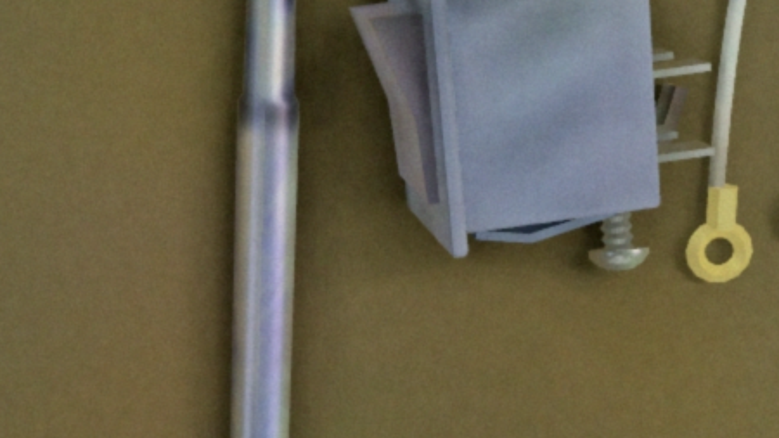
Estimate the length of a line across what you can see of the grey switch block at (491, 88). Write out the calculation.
Physical size: about 2.9 cm
Edge pixels: (391, 117), (650, 43)
Size in pixels = sqrt((650 - 391)^2 + (117 - 43)^2) = 269 px
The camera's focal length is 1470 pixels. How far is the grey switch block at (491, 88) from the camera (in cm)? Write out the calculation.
Depth = focal length * physical size / size in pixels = 1470 * 2.9 / 269 = 15.8 cm
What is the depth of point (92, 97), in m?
0.175
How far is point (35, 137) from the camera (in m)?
0.177
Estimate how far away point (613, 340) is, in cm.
18.0
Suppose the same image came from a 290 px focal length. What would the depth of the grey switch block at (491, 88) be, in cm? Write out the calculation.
Depth = focal length * physical size / size in pixels = 290 * 2.9 / 269 = 3.1 cm
